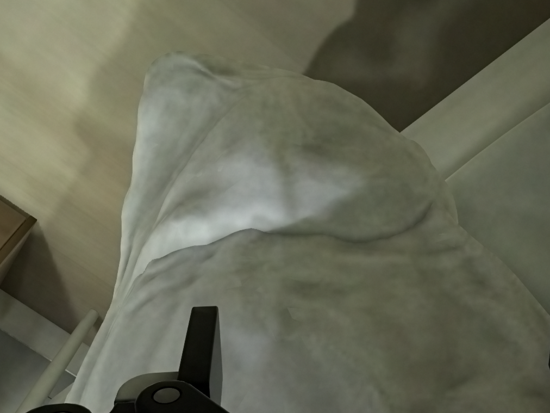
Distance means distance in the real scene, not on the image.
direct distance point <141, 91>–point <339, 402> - 86.3 centimeters.
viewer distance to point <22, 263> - 161.2 centimeters.
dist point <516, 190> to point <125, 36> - 75.0 centimeters.
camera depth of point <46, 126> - 114.7 centimeters.
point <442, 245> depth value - 26.8 centimeters.
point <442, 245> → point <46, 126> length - 103.7 centimeters.
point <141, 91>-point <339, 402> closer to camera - Point <339, 402>.
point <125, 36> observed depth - 91.9 centimeters.
